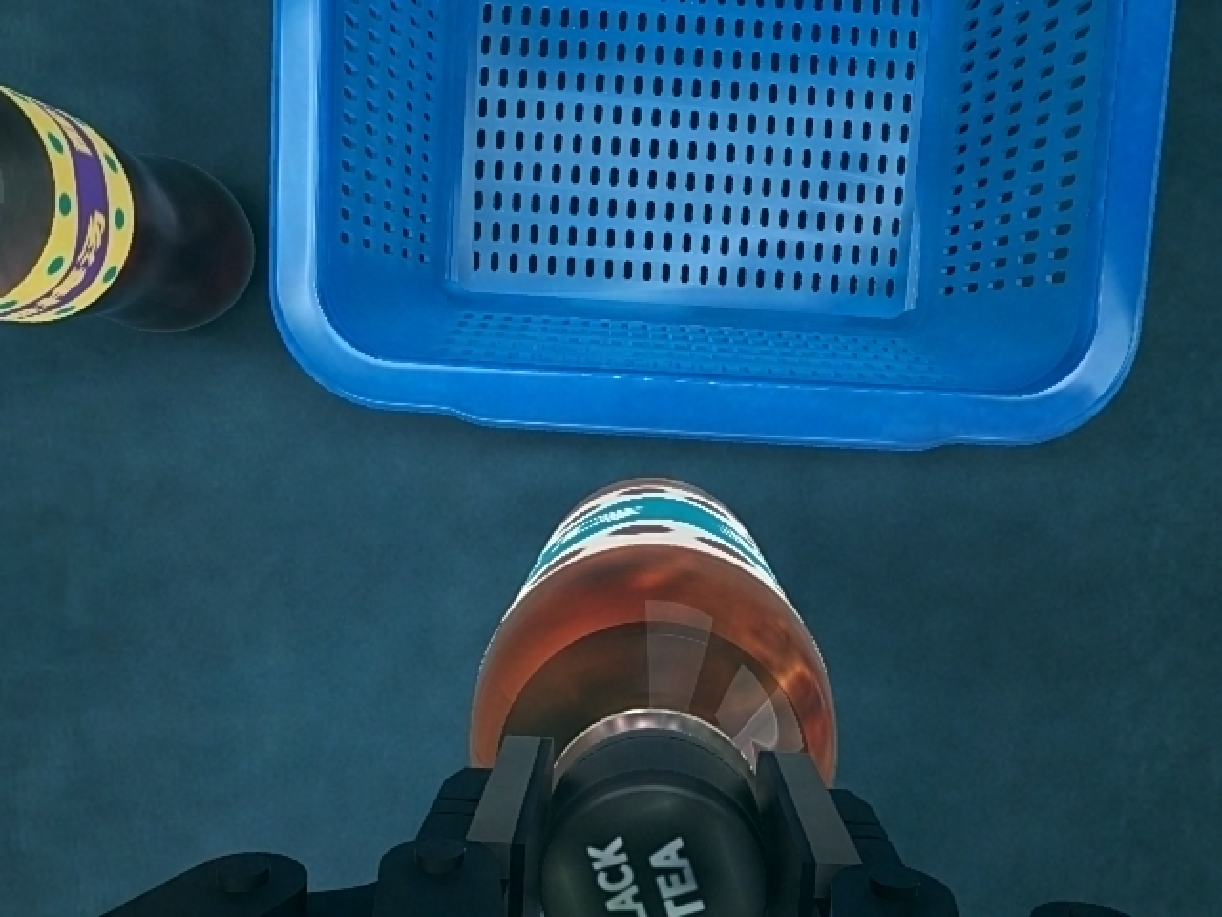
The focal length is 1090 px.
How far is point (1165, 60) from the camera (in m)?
0.323
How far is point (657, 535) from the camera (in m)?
0.204
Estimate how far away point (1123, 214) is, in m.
0.327
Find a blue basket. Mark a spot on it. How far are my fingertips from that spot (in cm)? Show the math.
Where the fingertips would meet: pixel (653, 829), depth ~ 14.9 cm
Blue basket: pixel (869, 381), depth ~ 34.5 cm
Forward = object depth - fingertip depth = 34.5 - 14.9 = 19.6 cm
Right of the fingertips ~ 7.6 cm
Down from the fingertips ~ -7.5 cm
Straight-line distance = sqrt(forward**2 + right**2 + down**2) = sqrt(19.6**2 + 7.6**2 + (-7.5)**2) = 22.3 cm
